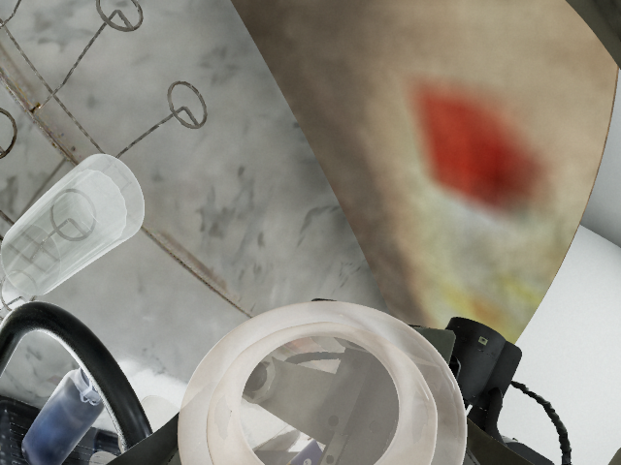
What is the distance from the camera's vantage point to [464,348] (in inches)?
7.61

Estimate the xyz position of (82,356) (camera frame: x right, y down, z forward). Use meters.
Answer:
(-0.122, 0.066, 0.117)

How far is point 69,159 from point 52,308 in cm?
13.9

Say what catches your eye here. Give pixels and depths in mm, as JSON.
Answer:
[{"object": "blue squeeze bottle", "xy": [68, 425], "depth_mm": 188}, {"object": "glass", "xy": [57, 241], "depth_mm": 130}, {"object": "tap spout", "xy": [92, 356], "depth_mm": 118}, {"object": "wire rack", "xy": [110, 23], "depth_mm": 112}]

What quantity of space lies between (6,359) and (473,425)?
28.7 centimetres

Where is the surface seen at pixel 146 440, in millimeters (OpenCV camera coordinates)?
(-40, 50, 52)

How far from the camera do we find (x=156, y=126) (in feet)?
0.626

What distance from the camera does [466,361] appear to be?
0.613ft

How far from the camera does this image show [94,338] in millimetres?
128

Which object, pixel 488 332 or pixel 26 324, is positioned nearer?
pixel 26 324

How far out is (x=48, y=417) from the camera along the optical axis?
18.3 cm

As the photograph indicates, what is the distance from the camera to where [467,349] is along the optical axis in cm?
19.2

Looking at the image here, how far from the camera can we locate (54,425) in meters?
0.182

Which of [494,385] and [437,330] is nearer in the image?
[437,330]

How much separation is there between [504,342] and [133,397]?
259 mm

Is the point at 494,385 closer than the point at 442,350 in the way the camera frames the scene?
No

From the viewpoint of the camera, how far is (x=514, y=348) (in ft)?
0.619

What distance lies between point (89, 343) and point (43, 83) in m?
0.211
